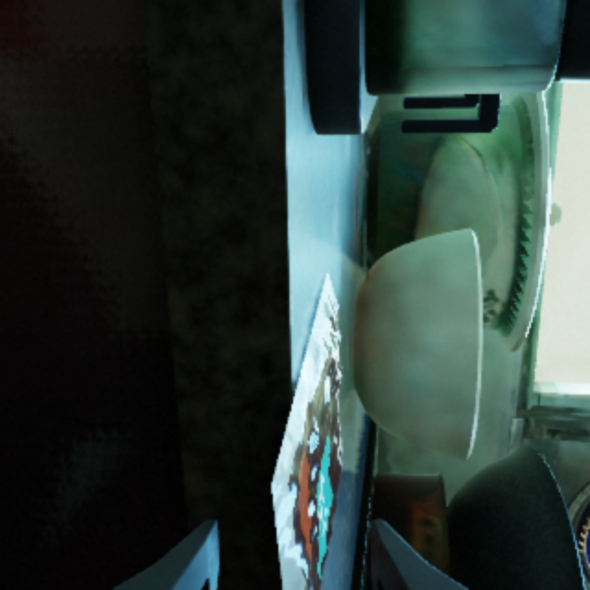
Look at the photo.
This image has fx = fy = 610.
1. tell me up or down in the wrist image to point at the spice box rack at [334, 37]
In this camera frame, the fingers aim at the spice box rack once they move up.
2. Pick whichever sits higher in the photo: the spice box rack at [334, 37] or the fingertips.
The spice box rack at [334, 37] is higher in the photo.
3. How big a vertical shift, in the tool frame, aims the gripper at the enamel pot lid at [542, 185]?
Aligning the fingers with the enamel pot lid at [542, 185], as seen in the wrist camera, takes a vertical move of 0.057 metres up.
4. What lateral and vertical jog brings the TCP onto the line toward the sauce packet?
The planar move that aligns the end effector with the sauce packet is 0.003 metres to the right and 0.018 metres down.
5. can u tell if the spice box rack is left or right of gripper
Relative to the end effector, the spice box rack falls on the right.
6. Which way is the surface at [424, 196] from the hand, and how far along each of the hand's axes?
The three-part move needed to put the fingertips on the surface at [424, 196] is 0.099 metres to the right, 0.045 metres up and 0.359 metres forward.
